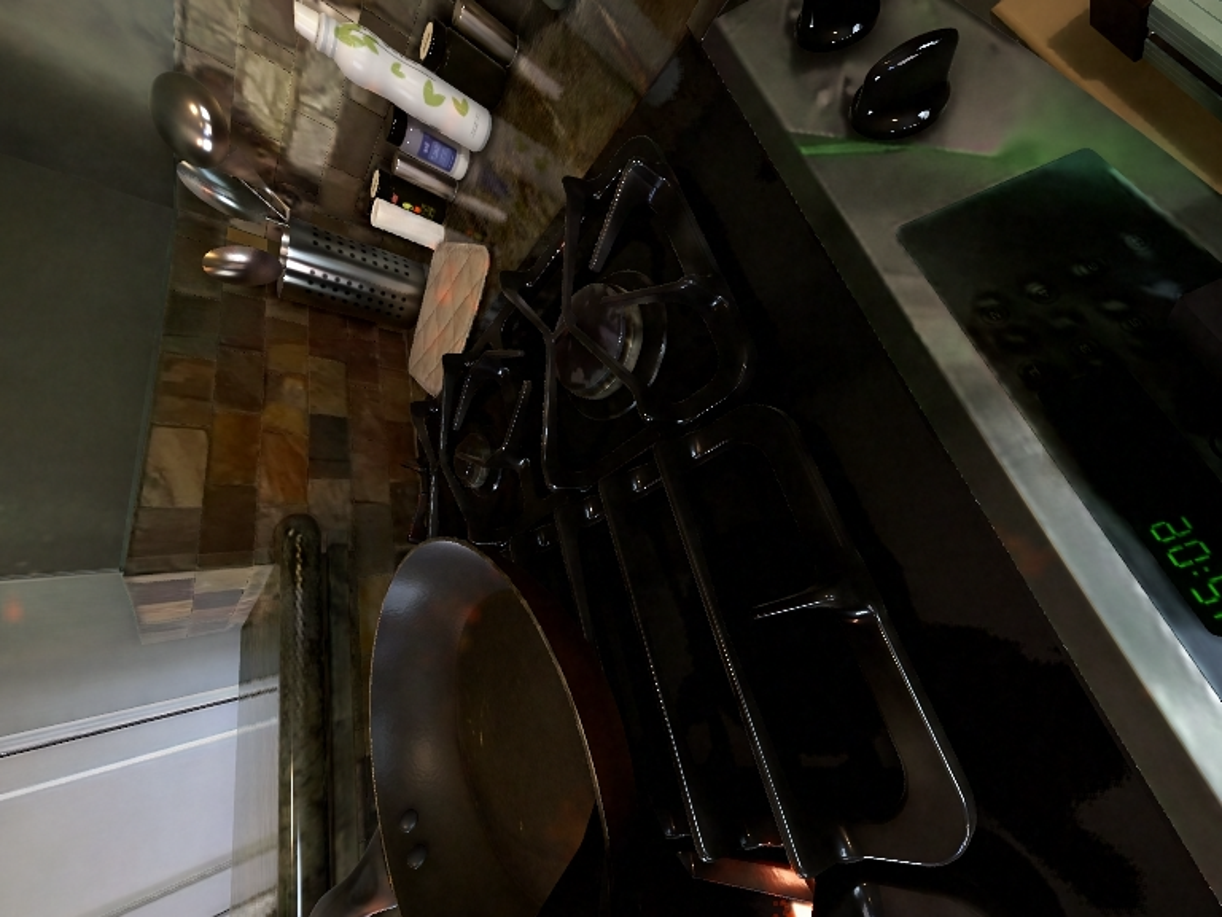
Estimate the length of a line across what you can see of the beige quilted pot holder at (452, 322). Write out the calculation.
Real span ≈ 20.7 cm
Edge pixels: (429, 394), (465, 243)
Apparent span = sqrt((465 - 429)^2 + (394 - 243)^2) = 155 px
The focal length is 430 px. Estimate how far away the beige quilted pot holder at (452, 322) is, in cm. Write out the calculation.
Distance from the camera = focal length * real span / apparent span = 430 * 20.7 / 155 = 57.4 cm
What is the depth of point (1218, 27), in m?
0.186
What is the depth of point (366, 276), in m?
0.641
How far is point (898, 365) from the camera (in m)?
0.209
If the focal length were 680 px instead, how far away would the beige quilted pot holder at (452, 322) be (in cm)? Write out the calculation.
Distance from the camera = focal length * real span / apparent span = 680 * 20.7 / 155 = 90.8 cm
